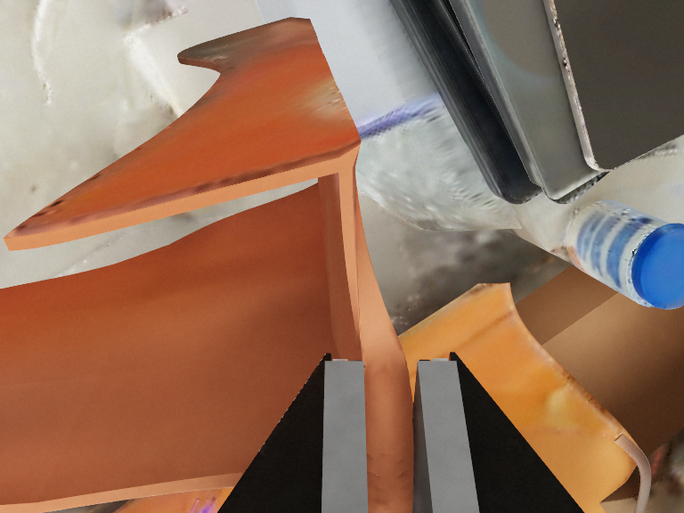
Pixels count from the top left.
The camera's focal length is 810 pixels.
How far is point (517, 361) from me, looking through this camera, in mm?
I'd estimate 449 mm.
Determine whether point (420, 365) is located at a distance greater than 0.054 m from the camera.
Yep.
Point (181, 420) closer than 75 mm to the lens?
Nope.
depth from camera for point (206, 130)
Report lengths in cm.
Roughly 17.0 cm.
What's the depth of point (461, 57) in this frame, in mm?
Estimated at 417 mm.
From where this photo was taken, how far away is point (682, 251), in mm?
It's 435 mm away.
